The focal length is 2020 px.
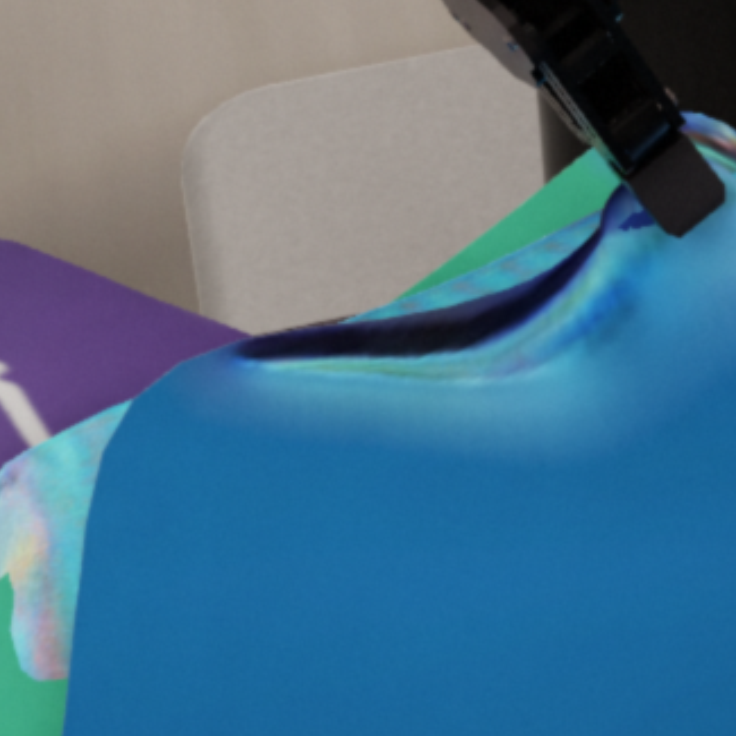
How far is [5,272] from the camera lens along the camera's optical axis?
0.584 m

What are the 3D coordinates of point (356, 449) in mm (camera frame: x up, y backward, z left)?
(-19, -469, 3)

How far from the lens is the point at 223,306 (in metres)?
1.077

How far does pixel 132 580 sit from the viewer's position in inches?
17.94

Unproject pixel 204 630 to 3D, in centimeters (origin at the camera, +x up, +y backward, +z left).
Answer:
(-5.7, -44.3, 3.5)

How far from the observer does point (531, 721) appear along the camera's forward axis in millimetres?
419

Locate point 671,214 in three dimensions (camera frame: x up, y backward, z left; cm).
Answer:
(3.6, -47.2, -7.1)

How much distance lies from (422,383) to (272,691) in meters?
0.088

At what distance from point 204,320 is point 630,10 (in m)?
0.294

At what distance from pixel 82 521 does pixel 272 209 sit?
25.37 inches

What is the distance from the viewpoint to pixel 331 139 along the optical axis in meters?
1.158

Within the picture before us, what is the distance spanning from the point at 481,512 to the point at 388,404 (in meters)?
0.038

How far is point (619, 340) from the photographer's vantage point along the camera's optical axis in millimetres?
475

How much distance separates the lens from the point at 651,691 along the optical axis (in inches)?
16.59

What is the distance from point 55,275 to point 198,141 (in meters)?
0.599

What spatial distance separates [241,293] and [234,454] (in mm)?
612

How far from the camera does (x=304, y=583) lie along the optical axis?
1.472ft

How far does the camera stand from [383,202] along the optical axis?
1.116 meters
